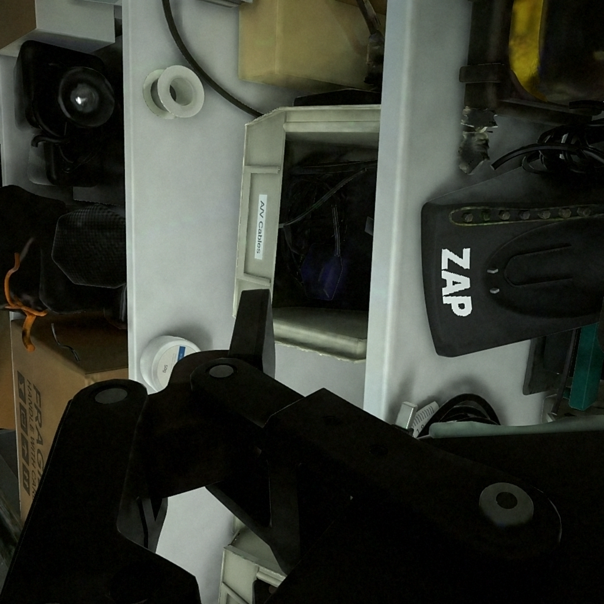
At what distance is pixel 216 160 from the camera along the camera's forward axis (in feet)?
1.937

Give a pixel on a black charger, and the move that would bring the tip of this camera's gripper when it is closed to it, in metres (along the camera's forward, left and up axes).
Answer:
[521, 222], offset (0.128, -0.073, 0.037)

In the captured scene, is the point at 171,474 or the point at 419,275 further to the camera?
the point at 419,275

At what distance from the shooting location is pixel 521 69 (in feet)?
0.950

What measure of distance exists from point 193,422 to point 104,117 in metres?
0.732

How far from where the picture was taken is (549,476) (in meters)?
0.086

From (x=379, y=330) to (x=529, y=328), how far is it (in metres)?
0.081

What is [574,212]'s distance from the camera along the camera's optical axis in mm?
294

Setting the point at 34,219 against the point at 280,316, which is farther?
the point at 34,219

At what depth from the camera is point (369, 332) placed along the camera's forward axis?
0.325 meters

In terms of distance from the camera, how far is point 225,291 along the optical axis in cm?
62.2

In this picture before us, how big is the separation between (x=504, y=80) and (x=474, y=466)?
26.5 centimetres

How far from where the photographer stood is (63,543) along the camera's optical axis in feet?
0.243

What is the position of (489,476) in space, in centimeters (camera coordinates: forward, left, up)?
(7.5, -2.3, -2.2)

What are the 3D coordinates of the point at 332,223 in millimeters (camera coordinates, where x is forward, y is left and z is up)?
(612, -31, 80)

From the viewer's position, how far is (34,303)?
0.837 meters

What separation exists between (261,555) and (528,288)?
0.446 meters

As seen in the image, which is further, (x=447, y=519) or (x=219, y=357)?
(x=219, y=357)
